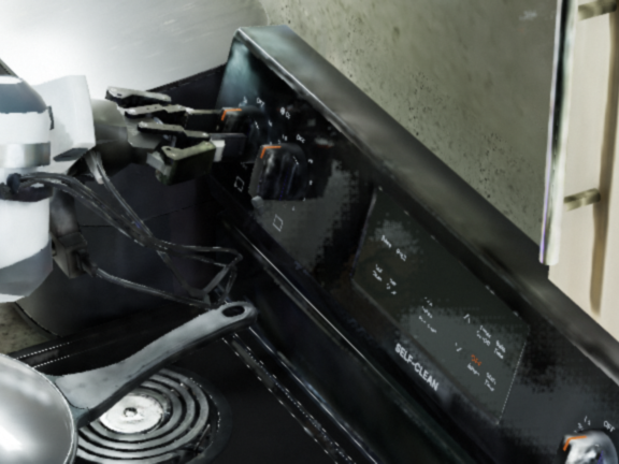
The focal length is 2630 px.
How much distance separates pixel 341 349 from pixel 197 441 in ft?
0.56

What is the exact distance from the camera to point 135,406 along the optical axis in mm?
2385

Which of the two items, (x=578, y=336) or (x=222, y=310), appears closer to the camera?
(x=578, y=336)

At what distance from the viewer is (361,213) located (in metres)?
2.24

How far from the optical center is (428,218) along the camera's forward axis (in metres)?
2.16

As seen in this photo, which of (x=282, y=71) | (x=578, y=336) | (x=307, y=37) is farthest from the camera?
(x=307, y=37)

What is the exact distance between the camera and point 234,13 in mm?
2506

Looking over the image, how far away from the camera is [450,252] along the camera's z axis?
2.13 m

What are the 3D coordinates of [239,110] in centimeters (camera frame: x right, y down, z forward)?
(-6.3, -10.9, 235.6)

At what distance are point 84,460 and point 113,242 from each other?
24.3 centimetres

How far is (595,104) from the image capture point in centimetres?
153.0

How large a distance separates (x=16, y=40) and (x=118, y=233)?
20.8cm

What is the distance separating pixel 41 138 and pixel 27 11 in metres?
0.43

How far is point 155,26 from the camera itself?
2.49 m

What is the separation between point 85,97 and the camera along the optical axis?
2.19 metres

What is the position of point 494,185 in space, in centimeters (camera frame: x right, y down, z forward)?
(16.1, -4.1, 228.6)

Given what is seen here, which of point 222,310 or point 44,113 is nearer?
point 44,113

